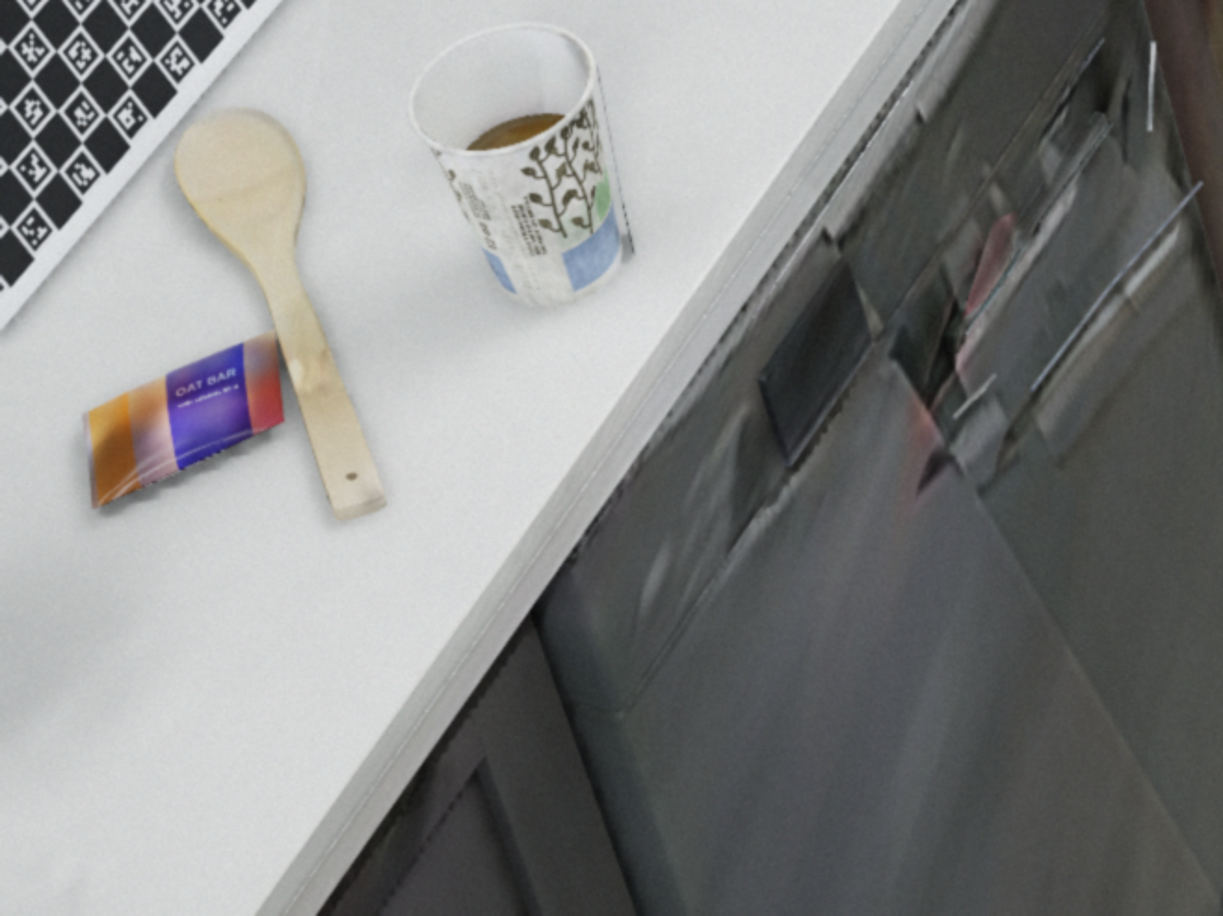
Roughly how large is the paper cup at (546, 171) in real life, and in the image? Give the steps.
Actual size: about 13.3 cm
Edge pixels: (470, 35), (608, 280)
Size in the image = sqrt((608 - 470)^2 + (280 - 35)^2) = 281 px
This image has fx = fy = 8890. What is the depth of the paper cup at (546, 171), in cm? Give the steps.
Depth = focal length * actual size / size in the image = 8890 * 13.3 / 281 = 420.8 cm
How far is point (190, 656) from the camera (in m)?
4.04
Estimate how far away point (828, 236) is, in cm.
426.2
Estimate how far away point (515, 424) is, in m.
4.11
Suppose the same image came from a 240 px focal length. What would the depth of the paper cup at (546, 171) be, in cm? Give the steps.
Depth = focal length * actual size / size in the image = 240 * 13.3 / 281 = 11.4 cm
